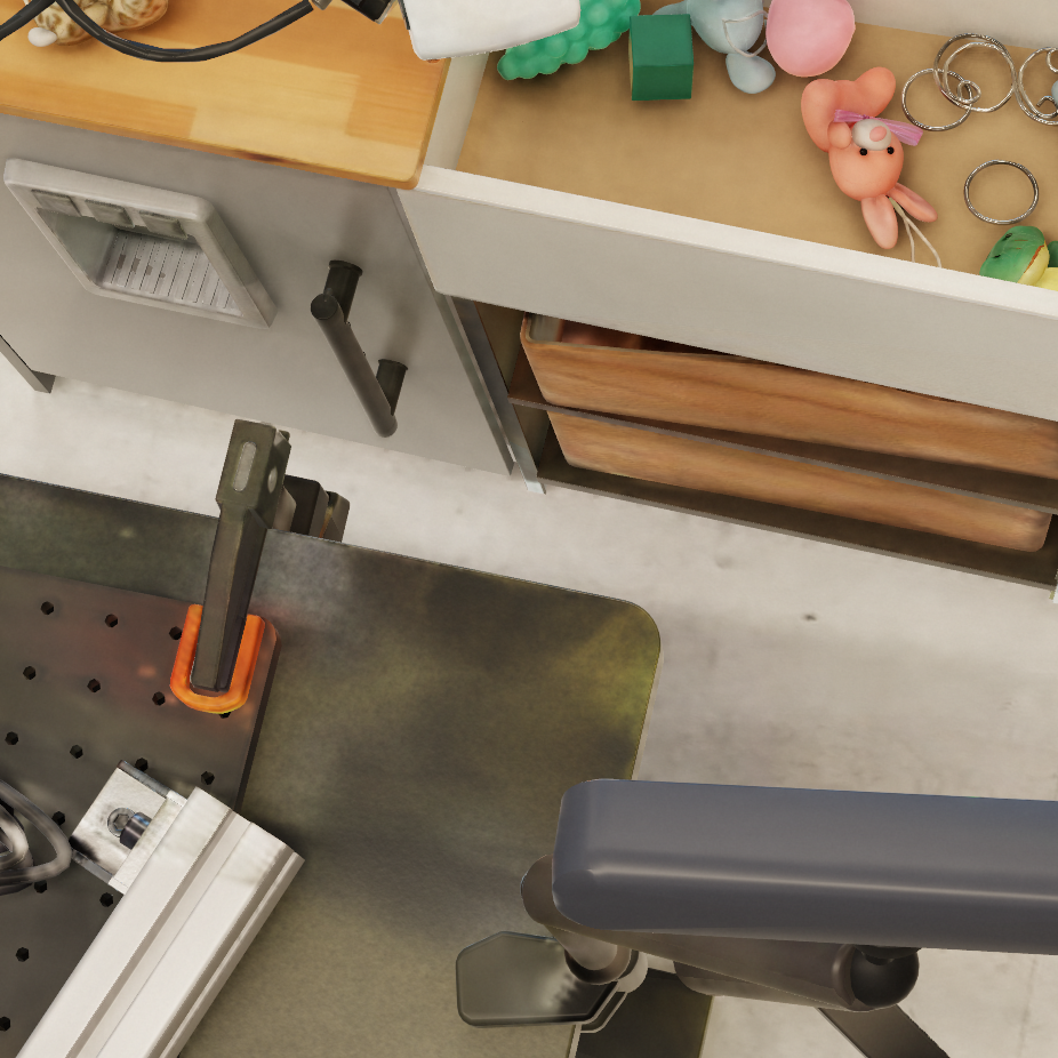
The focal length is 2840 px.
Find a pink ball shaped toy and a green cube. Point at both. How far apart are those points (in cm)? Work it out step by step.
Pink ball shaped toy: at (796, 10), depth ≈ 133.8 cm
Green cube: at (652, 56), depth ≈ 134.2 cm
Difference across the image ≈ 7.1 cm
Depth difference = 134.2 - 133.8 = 0.4 cm
Straight-line distance = sqrt(difference across the image^2 + depth difference^2) = sqrt(7.1^2 + 0.4^2) = 7.1 cm
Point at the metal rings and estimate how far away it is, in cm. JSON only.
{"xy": [953, 99], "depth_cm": 134.8}
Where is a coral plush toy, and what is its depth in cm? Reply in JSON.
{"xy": [875, 159], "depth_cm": 131.0}
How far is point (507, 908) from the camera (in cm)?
103.5
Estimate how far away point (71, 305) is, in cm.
163.7
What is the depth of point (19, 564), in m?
1.087
